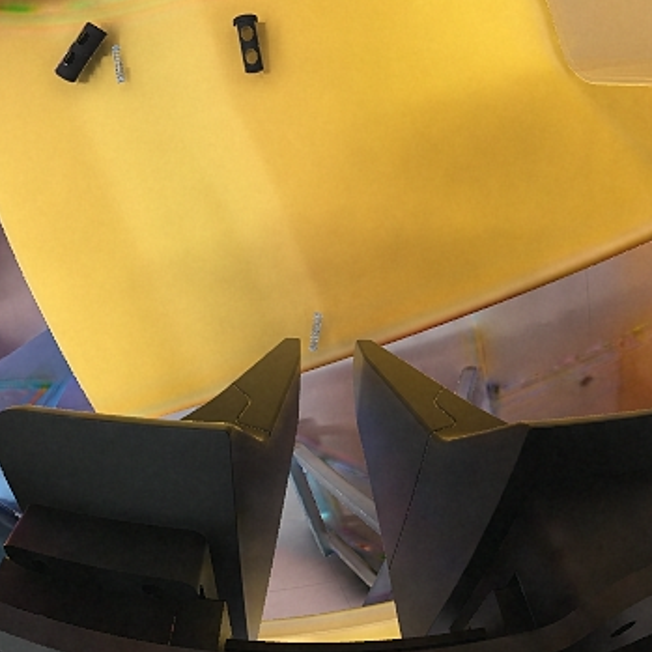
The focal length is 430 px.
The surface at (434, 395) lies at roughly 76 millimeters from the camera.
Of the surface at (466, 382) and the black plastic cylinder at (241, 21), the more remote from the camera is the surface at (466, 382).
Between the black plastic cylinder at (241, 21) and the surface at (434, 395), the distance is 104 millimeters.
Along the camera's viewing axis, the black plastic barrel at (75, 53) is 92 millimeters out.
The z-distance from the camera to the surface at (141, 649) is 27 millimeters.
